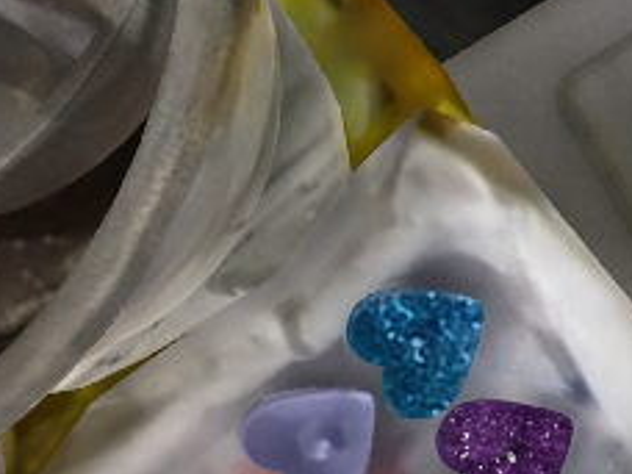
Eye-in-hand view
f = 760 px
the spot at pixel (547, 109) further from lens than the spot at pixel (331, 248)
Yes
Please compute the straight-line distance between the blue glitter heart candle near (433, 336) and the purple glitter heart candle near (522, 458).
1.7 in
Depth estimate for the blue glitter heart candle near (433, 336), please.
8.1 in
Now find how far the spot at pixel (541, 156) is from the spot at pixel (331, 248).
27.1 in
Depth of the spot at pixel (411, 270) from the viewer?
8.4 in
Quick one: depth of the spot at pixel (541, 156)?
32.9 in
